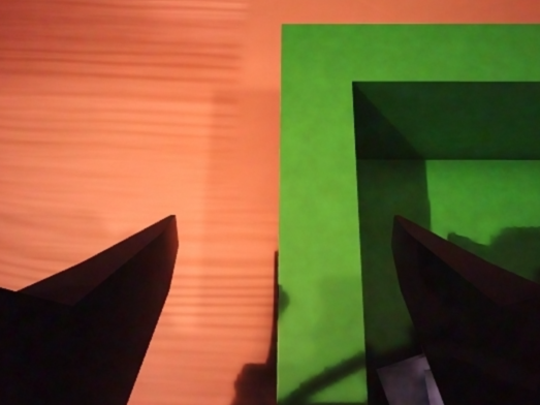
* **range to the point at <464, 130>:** 6.8 inches
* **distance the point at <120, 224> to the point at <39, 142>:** 2.2 inches
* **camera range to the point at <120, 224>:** 7.8 inches
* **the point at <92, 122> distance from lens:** 8.5 inches
